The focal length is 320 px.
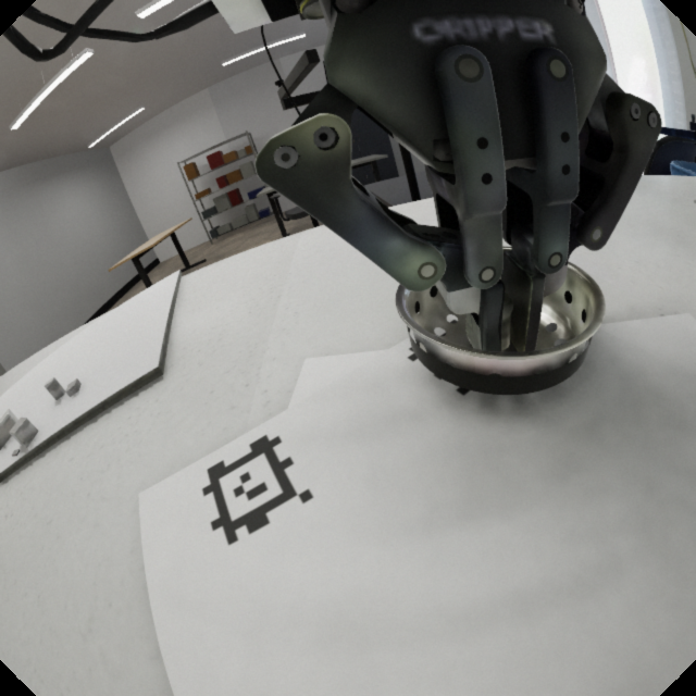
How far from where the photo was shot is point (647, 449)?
69 millimetres

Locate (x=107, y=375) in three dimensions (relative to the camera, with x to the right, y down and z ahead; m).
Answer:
(-0.200, 0.023, 0.215)

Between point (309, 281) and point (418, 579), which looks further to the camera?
point (309, 281)

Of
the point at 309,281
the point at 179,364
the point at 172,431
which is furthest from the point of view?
the point at 309,281

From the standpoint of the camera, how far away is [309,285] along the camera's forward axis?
0.247 meters

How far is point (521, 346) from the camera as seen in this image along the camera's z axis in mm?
113

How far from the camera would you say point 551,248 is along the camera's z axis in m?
0.081

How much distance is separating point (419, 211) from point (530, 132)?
11.81 inches

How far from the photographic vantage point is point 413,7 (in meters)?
0.041

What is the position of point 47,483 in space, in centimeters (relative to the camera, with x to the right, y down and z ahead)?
(-20.7, 9.3, 13.8)

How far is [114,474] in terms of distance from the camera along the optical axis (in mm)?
133

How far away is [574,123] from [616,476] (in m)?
0.100

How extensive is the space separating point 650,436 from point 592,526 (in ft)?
0.135

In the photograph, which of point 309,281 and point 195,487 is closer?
point 195,487

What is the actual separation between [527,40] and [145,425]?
23.5cm

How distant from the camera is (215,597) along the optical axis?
7.4 centimetres

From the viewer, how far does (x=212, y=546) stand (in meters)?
0.090
